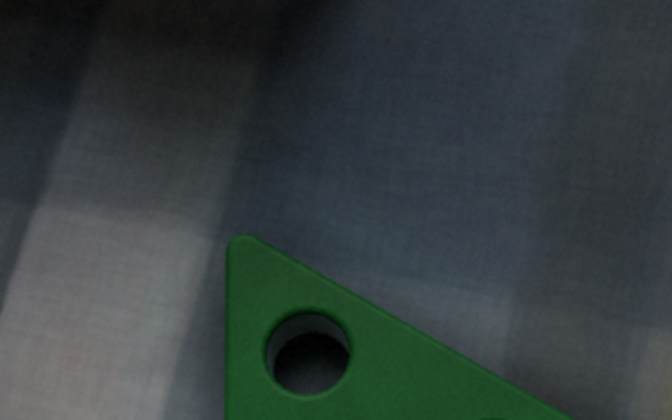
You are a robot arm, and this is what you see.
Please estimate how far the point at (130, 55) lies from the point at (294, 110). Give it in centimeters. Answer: 2.0 cm
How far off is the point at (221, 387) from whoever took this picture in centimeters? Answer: 15.4 cm
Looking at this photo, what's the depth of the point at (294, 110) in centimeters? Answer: 16.4 cm
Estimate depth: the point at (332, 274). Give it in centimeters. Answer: 15.7 cm
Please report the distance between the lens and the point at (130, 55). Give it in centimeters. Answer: 16.7 cm
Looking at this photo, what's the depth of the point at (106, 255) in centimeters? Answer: 15.9 cm
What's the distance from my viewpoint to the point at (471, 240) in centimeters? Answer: 15.7 cm
